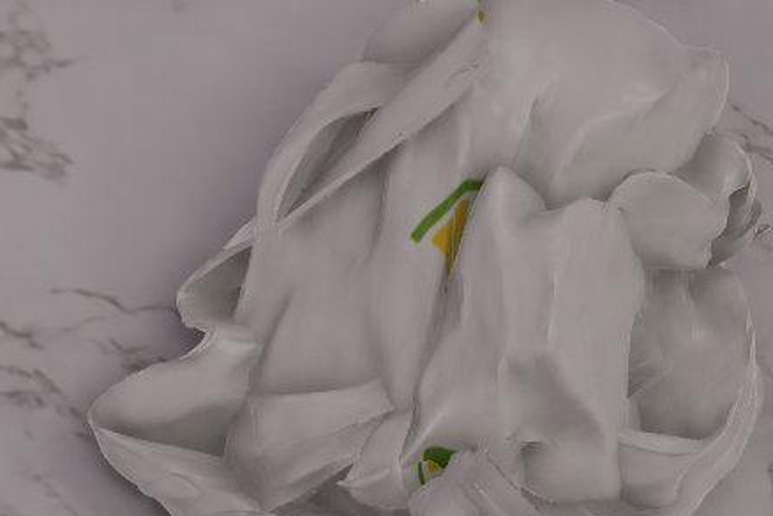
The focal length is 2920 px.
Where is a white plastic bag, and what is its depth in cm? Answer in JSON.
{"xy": [412, 387], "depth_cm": 89.4}
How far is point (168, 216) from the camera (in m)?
1.039
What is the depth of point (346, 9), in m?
1.093
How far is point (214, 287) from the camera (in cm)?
98.0
